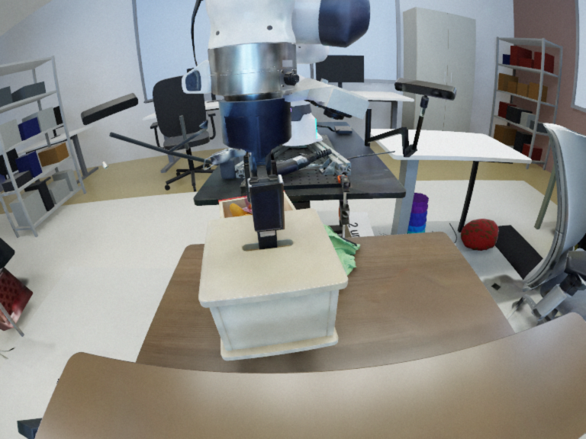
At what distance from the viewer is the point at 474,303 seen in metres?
0.43

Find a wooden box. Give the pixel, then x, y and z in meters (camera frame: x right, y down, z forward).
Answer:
[236, 289], at (-0.055, 0.068, 0.264)

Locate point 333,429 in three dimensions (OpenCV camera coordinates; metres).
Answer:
(0.032, 0.167, 0.180)

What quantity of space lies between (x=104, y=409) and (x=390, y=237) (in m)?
0.61

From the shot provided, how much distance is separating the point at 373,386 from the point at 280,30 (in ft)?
1.06

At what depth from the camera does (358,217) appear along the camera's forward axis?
1.71m

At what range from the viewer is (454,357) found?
0.22m

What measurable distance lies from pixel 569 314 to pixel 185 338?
0.56 meters

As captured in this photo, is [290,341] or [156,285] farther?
[156,285]

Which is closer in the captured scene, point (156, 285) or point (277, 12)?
point (277, 12)

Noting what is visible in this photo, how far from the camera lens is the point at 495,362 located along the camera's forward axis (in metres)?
0.20

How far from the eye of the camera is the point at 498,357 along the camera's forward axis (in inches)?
8.25

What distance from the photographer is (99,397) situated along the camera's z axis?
0.19m

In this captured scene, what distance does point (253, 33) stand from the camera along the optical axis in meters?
0.20

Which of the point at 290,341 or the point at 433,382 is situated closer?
the point at 433,382

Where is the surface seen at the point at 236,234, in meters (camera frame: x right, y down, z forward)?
(-0.070, 0.018, 0.344)

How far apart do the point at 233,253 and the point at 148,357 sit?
24.9 cm

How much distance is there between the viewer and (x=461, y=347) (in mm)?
355
